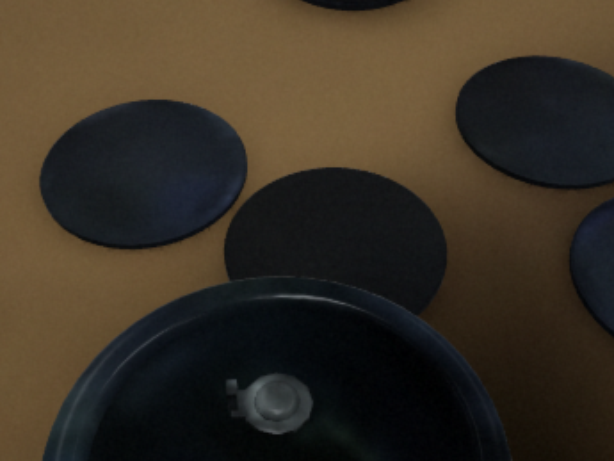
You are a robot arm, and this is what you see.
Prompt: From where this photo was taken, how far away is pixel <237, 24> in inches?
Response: about 7.4 inches

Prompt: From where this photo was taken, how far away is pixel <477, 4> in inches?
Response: about 7.6 inches

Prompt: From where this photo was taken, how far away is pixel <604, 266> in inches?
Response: about 5.4 inches

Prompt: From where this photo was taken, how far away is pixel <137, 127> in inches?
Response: about 6.3 inches

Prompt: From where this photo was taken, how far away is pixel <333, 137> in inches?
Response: about 6.4 inches

